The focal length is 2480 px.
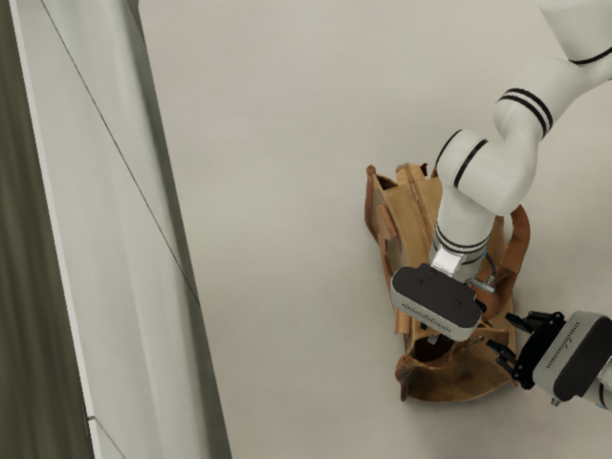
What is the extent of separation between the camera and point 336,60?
3.051 metres

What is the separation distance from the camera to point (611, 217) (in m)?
2.975

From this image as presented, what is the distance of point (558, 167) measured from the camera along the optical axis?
9.827ft

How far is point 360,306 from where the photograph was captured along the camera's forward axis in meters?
2.968

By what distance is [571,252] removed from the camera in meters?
2.967

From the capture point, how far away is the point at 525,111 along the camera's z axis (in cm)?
246.0

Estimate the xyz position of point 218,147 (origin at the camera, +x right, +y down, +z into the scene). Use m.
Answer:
(-0.107, -0.100, 3.032)

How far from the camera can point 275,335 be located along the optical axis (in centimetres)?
296.6

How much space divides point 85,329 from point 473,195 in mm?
634

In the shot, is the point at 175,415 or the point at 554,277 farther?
the point at 554,277

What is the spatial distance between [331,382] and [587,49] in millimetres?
616

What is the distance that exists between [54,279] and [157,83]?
0.784 metres

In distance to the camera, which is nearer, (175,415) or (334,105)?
(175,415)

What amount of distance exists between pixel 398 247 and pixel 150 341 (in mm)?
455

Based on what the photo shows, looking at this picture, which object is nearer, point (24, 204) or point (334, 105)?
point (334, 105)

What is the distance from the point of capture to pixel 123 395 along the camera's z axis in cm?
211.1

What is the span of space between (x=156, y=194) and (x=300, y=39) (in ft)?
0.966

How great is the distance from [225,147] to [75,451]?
0.834 metres

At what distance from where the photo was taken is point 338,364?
9.682ft

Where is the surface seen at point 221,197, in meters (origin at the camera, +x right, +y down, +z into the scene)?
(-0.103, -0.039, 3.015)

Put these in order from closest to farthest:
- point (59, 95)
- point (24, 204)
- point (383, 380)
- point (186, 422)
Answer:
point (59, 95), point (186, 422), point (383, 380), point (24, 204)

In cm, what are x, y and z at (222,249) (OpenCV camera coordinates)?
(-10.1, 2.4, 299.8)

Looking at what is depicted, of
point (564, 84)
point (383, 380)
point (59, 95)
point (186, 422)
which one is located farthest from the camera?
point (383, 380)
